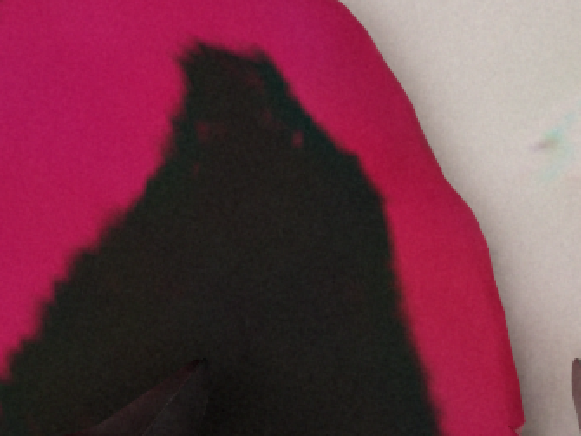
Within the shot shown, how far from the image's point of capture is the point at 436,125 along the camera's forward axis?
0.181 meters

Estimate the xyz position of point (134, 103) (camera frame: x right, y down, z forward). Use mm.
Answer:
(-32, -24, 180)

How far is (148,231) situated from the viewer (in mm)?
169

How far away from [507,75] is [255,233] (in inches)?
2.70

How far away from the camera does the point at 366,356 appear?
0.155 metres

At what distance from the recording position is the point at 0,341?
0.167m

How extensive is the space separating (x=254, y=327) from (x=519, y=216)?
59 mm

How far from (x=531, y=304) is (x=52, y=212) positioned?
98 mm

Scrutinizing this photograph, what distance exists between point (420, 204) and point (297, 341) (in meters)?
0.036

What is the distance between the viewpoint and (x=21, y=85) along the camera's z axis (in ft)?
0.617

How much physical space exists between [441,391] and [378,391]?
0.011 meters

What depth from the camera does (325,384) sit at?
0.154 meters

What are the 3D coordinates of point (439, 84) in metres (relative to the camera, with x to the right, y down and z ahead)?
(0.034, -0.030, 0.185)

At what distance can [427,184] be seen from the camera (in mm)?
167

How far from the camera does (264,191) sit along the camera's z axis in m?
0.167

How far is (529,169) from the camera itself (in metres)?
0.173

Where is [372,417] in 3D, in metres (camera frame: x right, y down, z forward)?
(0.015, 0.036, 0.150)
